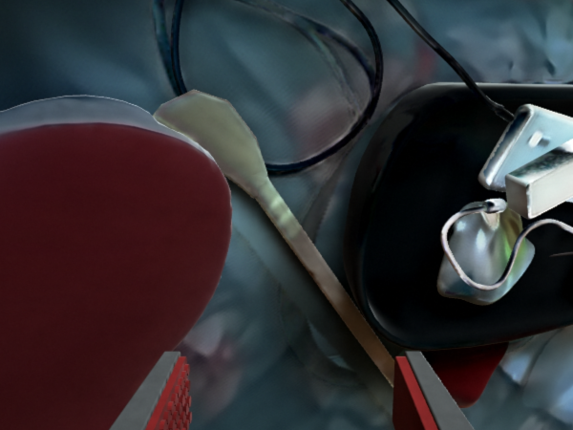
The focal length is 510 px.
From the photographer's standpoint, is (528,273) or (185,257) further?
(528,273)

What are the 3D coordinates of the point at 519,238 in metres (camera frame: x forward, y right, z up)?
(0.382, 0.175, -0.017)

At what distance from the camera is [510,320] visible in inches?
16.53

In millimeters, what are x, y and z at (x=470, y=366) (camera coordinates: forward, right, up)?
(462, 166, -137)

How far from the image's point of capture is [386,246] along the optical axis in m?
0.38

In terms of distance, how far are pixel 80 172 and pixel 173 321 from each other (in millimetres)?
96

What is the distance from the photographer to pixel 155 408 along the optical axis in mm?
124

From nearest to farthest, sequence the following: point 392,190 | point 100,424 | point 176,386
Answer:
point 176,386
point 100,424
point 392,190

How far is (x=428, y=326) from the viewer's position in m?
0.40

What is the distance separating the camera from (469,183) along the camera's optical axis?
1.266ft

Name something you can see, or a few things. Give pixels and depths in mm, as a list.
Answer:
- white adapter (531, 182): 337 mm
- white power bank (541, 138): 350 mm
- cream back scratcher (197, 119): 317 mm

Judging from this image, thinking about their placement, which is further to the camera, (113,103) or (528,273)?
(528,273)

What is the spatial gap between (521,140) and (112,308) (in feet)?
0.91

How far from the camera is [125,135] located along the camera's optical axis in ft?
0.84

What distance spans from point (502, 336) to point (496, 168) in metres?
0.14

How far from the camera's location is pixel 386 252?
1.257ft

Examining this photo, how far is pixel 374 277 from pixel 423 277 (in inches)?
1.64

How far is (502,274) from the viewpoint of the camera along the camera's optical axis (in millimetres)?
383
